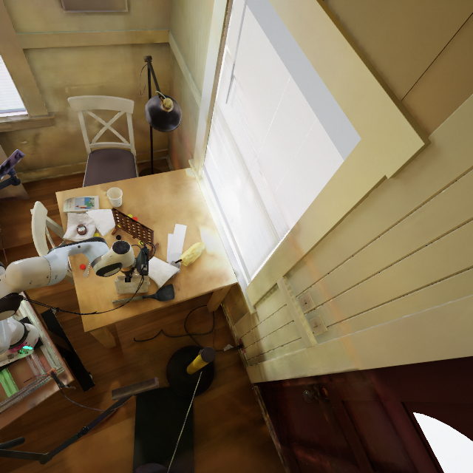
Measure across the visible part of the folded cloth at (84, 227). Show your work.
Real span ≈ 15.9 cm
Opposite edges: (67, 227), (95, 227)
Span in pixels = 95 - 67 = 28 px
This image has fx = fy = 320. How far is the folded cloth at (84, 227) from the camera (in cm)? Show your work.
Depth = focal length × real span / span in pixels = 320 × 15.9 / 28 = 181.7 cm
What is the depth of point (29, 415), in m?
2.050
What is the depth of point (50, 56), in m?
1.956
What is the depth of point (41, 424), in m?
2.042
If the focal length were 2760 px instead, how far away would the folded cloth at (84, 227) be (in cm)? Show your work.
Depth = focal length × real span / span in pixels = 2760 × 15.9 / 28 = 1567.3 cm
